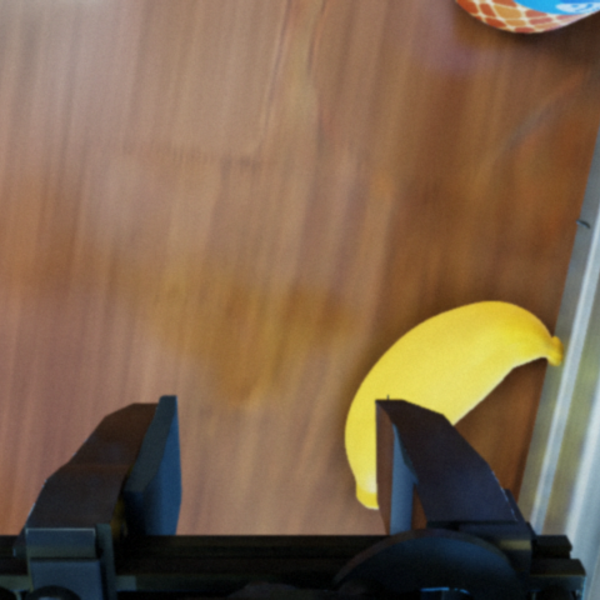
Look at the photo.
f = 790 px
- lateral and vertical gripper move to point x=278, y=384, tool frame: 2 millimeters left, then 22 millimeters down
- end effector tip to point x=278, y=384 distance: 80 millimeters
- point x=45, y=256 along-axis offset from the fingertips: 79 millimeters
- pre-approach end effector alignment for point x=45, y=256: 73 millimeters left, then 20 millimeters up
